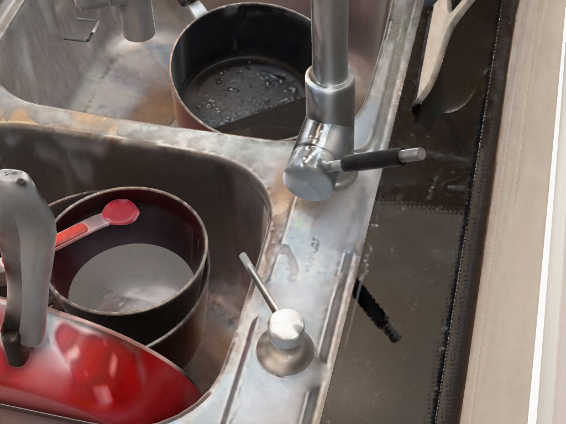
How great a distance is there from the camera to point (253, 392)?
0.752 meters

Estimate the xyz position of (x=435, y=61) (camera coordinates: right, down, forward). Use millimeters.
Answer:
(134, -133, 907)

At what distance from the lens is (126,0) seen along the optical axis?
703 millimetres

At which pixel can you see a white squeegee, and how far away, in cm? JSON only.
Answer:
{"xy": [444, 20], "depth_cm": 93.8}

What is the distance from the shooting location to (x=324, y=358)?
767mm

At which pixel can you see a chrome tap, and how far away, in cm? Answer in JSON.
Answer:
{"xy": [339, 122], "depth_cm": 83.5}

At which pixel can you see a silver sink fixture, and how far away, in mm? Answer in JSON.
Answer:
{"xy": [281, 328], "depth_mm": 743}

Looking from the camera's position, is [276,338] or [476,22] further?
[476,22]

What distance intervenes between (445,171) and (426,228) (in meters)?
0.067

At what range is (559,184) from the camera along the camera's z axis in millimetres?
303

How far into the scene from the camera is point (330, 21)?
30.21 inches

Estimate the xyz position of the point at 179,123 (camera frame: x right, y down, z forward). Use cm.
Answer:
(-11.5, -9.8, 114.3)

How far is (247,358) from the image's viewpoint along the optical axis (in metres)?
0.772

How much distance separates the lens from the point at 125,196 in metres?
0.931

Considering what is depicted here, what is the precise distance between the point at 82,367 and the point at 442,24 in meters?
0.455

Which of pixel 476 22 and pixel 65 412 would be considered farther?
pixel 476 22

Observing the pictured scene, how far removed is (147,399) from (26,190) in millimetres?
232

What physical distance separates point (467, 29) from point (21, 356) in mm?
538

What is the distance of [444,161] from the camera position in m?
0.878
